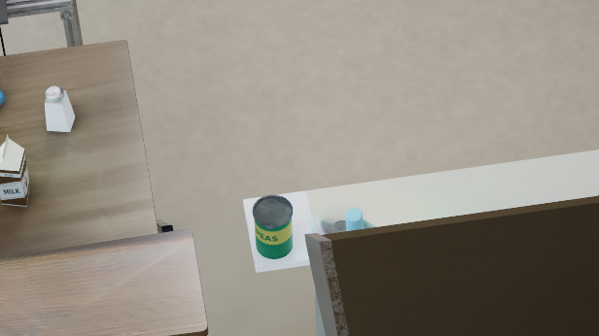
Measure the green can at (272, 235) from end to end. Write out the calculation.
Real span: about 9.9 cm
Edges: (272, 195), (272, 259)
Apparent span = 259 - 195 = 64 px
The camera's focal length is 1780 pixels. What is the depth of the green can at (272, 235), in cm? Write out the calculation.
Depth = focal length * real span / apparent span = 1780 * 9.9 / 64 = 275.3 cm
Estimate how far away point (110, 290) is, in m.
2.32
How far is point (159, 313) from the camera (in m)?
2.30
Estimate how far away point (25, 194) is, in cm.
252.7
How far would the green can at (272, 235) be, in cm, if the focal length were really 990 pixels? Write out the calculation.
Depth = focal length * real span / apparent span = 990 * 9.9 / 64 = 153.1 cm
